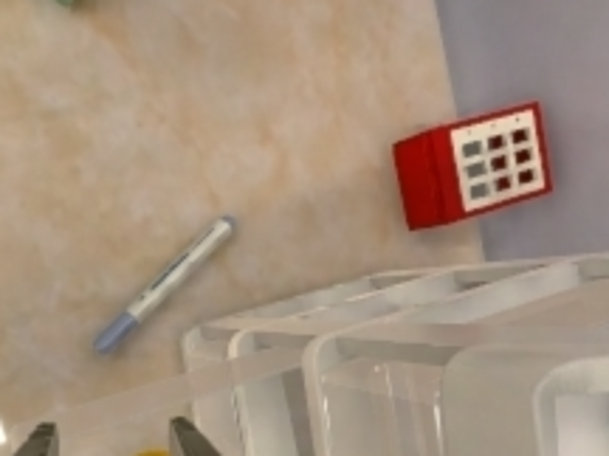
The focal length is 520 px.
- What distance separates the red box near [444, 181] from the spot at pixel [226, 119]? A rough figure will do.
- 15 cm
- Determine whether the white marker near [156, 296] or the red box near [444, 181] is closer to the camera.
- the white marker
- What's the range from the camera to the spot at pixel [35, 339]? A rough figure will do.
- 27 cm
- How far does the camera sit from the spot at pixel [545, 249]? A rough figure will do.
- 50 cm
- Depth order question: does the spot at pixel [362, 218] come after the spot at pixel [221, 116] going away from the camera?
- yes
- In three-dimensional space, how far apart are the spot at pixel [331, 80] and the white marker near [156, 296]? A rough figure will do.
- 20 cm
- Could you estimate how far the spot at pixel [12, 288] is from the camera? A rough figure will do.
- 27 cm
